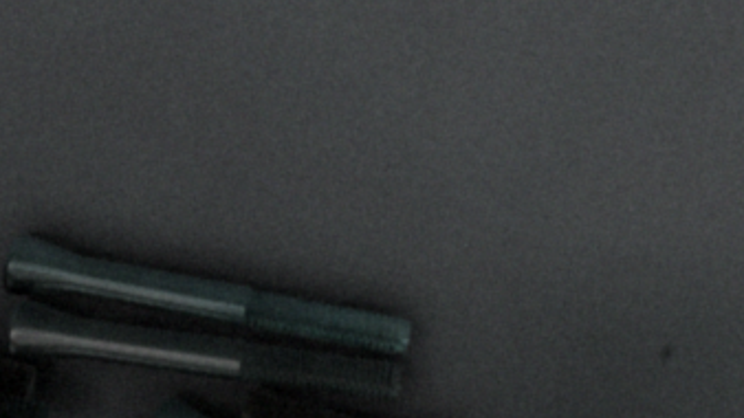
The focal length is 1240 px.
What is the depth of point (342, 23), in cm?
20.1
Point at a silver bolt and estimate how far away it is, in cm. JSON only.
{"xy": [210, 359], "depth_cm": 21.4}
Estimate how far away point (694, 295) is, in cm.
22.2
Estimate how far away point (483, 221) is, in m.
0.215
